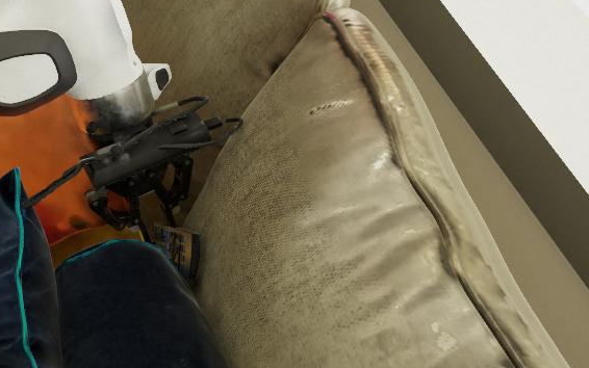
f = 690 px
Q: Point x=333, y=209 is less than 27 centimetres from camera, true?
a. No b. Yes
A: a
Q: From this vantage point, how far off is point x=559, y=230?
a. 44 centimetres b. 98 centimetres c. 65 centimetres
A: b
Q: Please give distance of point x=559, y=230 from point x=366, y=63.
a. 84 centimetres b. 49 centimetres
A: b
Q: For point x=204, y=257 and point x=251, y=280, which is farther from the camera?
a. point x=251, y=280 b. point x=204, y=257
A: b
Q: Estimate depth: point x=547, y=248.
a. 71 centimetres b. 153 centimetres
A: a
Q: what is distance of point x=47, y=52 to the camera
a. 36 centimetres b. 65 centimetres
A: b
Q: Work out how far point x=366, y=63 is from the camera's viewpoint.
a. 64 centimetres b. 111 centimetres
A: a
